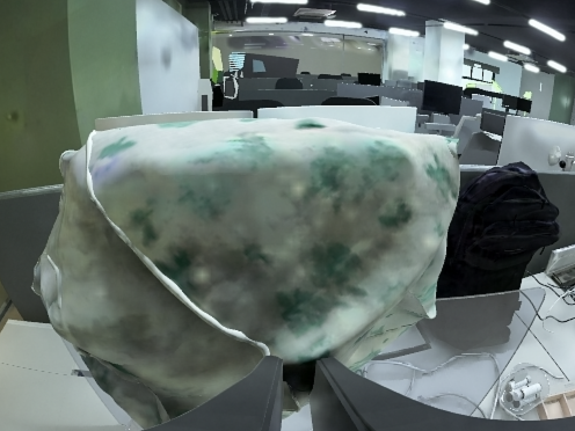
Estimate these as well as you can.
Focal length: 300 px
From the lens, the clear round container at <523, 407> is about 16.9 inches away.
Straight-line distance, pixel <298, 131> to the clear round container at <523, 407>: 30.1 inches.
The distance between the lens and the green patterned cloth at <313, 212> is 3.0 inches.
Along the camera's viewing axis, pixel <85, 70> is 46.0 inches out.
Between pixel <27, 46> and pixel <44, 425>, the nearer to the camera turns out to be pixel <44, 425>.
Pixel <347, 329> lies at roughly 3.0 inches from the camera.
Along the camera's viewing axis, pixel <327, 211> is 3.0 inches out.
